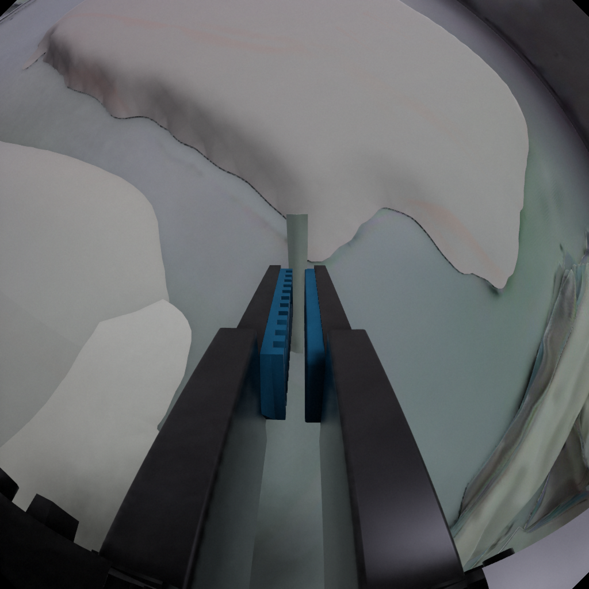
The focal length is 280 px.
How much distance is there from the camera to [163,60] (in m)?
0.116

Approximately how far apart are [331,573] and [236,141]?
161mm

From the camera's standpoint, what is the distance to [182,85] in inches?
4.66

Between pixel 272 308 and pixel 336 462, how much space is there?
1.54 inches

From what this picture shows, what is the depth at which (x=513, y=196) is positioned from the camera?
0.188 m

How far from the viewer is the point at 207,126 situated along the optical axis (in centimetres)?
12.8

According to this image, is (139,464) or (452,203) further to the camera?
(452,203)

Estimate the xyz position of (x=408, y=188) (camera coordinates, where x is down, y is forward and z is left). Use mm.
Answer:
(-66, 154, -70)

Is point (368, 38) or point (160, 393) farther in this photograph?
point (368, 38)

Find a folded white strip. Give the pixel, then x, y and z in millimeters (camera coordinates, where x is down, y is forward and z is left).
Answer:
(543, 440), at (130, 153, -222)

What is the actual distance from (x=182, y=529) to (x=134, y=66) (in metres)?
0.209

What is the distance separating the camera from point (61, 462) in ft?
0.302

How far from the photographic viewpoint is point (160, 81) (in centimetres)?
11.7

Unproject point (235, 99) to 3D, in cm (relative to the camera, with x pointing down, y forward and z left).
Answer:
(-10.6, 12.4, 3.2)

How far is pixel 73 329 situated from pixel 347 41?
0.259 meters

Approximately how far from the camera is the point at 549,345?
17.9 cm

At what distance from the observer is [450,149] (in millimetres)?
162

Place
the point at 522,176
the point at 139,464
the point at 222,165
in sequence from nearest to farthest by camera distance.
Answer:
1. the point at 139,464
2. the point at 222,165
3. the point at 522,176
